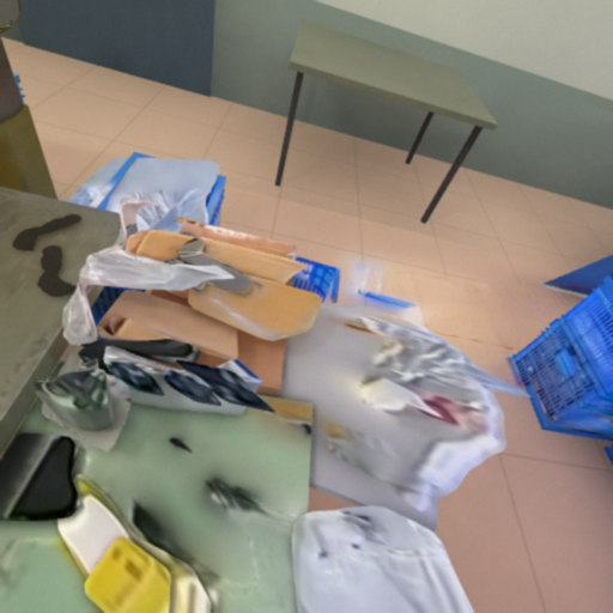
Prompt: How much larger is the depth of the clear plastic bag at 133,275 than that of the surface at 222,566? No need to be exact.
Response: 11 cm.

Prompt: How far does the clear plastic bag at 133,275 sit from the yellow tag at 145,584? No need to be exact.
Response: Somewhere around 46 cm.

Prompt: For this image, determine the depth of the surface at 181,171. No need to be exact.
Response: 133 cm from the camera.

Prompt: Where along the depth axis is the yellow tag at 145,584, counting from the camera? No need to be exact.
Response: The camera is 48 cm from the yellow tag at 145,584.

